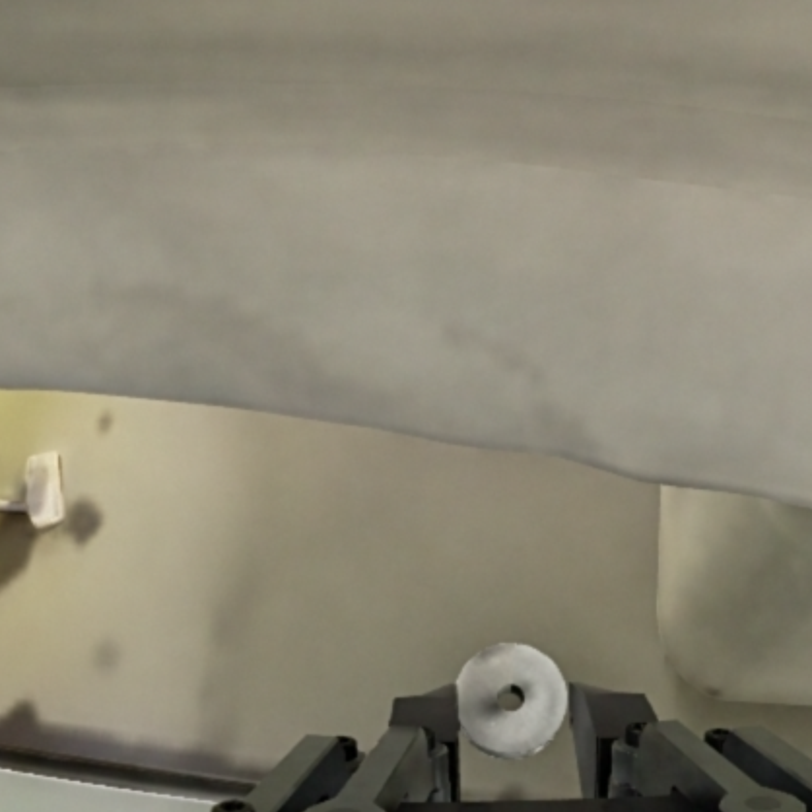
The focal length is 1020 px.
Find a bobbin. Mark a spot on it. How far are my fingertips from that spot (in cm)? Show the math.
Where the fingertips would meet: pixel (510, 695), depth ≈ 23.3 cm
Bobbin: pixel (509, 667), depth ≈ 23.1 cm
Forward = object depth − fingertip depth = 23.1 − 23.3 = -0.2 cm
Right of the fingertips ≈ 0.0 cm
Down from the fingertips ≈ -0.7 cm
Total distance = √(forward² + right² + down²) = √((-0.2)² + 0.0² + (-0.7)²) = 0.7 cm
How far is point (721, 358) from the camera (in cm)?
10.5
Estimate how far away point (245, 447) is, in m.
0.287
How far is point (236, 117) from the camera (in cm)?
7.9
